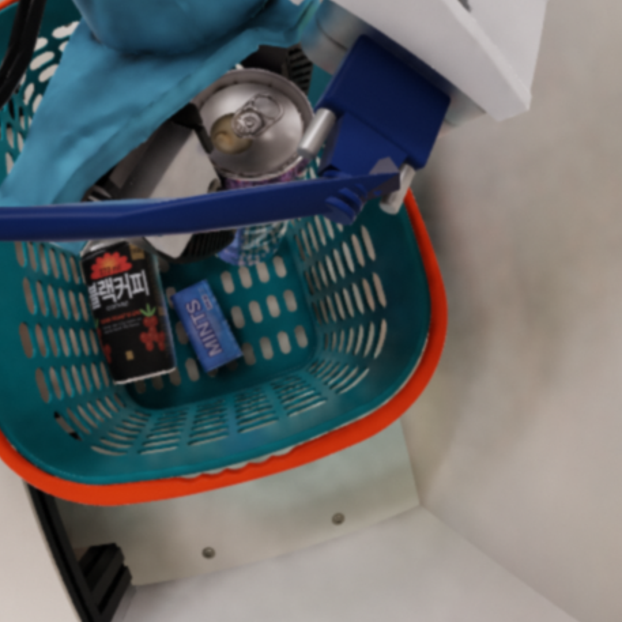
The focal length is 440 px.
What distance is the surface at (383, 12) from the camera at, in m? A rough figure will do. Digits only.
0.06

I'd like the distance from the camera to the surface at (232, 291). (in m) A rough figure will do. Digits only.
0.42

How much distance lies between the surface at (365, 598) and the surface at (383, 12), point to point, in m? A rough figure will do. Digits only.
0.36

